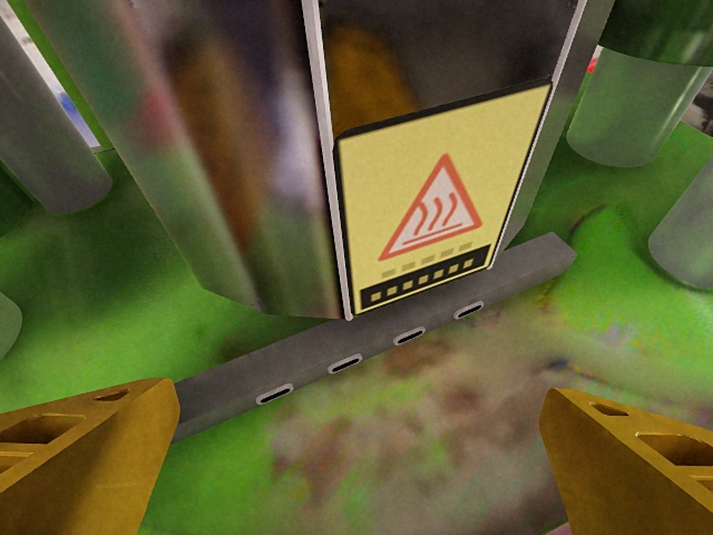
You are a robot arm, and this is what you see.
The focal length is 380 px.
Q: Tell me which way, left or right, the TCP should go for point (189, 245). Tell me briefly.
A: Left for point (189, 245).
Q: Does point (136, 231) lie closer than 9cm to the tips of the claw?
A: nope
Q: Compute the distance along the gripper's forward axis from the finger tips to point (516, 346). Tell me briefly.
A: Something like 4.5cm.
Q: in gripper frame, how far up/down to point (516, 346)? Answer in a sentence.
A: It's 1.9cm down in the gripper's frame.
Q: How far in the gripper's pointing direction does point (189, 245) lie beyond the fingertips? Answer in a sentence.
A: That'd be 1.6cm.
